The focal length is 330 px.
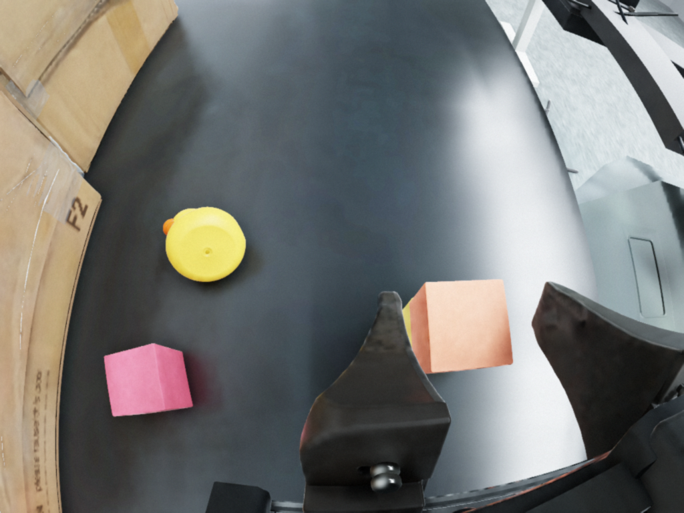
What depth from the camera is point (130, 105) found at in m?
0.264

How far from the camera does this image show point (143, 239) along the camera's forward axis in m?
0.211

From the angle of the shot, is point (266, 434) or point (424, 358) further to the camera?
point (266, 434)

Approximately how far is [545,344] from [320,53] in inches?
11.82

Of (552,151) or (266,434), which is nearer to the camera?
(266,434)

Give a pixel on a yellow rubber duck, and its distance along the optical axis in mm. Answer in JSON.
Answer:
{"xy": [214, 241], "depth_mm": 179}

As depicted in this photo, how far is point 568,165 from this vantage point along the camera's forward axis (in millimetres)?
1141

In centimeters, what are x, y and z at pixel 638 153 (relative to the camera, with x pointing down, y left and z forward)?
(-53.3, -154.0, 119.1)

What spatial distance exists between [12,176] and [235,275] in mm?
159

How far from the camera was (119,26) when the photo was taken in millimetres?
221

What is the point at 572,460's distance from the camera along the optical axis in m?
0.152

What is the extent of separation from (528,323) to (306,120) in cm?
21.7

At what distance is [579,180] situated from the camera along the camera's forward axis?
3.657 ft

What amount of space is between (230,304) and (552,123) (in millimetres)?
1582

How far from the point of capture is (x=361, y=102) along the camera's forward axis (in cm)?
25.2

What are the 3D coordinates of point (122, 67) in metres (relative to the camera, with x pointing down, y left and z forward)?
(-0.191, 0.222, 0.248)

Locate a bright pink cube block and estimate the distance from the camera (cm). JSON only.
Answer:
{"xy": [129, 373], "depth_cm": 14.5}

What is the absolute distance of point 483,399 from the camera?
0.172 m

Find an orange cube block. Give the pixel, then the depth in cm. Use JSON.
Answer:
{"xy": [445, 312], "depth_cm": 12.1}

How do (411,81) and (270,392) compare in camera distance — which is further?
(411,81)
